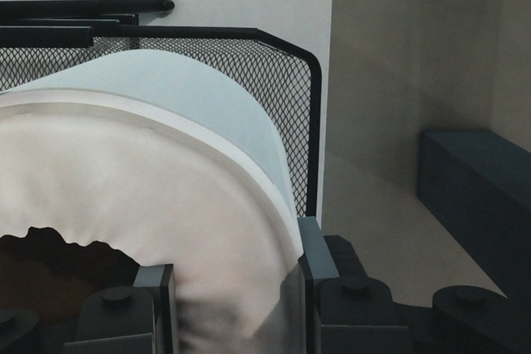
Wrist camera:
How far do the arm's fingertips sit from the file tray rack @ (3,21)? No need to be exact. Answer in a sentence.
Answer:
It measures 0.25 m.
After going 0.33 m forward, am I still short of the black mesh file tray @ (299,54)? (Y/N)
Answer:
N
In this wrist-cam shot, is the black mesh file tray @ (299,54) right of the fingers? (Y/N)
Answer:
Y
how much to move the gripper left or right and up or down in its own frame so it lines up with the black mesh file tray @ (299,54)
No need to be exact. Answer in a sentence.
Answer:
Move the gripper 0.04 m right and 0.03 m up.
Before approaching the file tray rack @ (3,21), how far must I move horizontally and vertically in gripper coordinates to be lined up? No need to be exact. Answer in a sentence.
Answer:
To line the gripper up with the file tray rack @ (3,21) in its own frame, it should move 0.12 m left and 0.05 m up.
